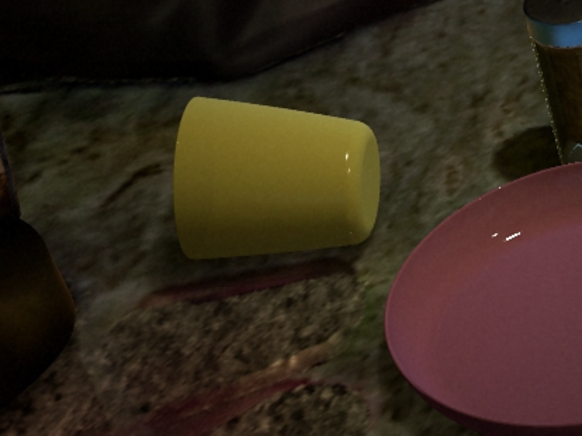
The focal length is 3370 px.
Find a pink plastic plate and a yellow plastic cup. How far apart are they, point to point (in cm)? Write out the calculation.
Pink plastic plate: at (541, 343), depth ≈ 148.4 cm
Yellow plastic cup: at (272, 201), depth ≈ 153.9 cm
Difference in the image plane ≈ 13.7 cm
Depth difference = 153.9 - 148.4 = 5.5 cm
Straight-line distance = sqrt(difference in the image plane^2 + depth difference^2) = sqrt(13.7^2 + 5.5^2) = 14.8 cm
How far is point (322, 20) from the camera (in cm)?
171.7
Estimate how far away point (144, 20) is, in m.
1.727
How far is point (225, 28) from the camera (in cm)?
171.1
